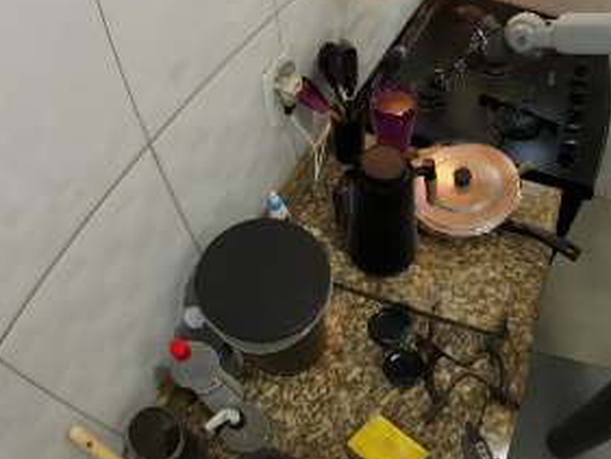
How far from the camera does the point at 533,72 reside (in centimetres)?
131.8

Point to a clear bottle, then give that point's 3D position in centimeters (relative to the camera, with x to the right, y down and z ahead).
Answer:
(212, 379), at (-15.3, 23.4, 76.4)

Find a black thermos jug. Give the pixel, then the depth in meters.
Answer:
[379,231], 0.876 meters

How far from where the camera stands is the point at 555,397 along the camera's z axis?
4.511 ft

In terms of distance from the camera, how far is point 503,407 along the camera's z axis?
2.624 feet

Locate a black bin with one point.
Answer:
[248, 262]

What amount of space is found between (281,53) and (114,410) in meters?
0.662

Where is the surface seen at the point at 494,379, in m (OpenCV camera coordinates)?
(0.322, 0.279, 0.832)

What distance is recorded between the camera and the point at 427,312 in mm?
928

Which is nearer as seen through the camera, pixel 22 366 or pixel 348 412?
pixel 22 366

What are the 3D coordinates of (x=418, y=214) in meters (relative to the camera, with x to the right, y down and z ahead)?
(0.230, -0.030, 1.006)

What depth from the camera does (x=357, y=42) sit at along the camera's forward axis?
1.169 metres

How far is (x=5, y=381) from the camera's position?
511 millimetres

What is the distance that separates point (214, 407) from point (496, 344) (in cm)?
52.8

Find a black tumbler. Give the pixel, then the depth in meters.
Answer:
(151, 425), 0.780 meters

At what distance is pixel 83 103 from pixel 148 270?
0.290 m

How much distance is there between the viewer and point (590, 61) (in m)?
1.329

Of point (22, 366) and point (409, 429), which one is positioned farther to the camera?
point (409, 429)

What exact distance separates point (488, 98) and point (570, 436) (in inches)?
36.81

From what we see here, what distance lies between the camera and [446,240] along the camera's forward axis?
101.2 centimetres

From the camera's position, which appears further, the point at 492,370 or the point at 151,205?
the point at 492,370
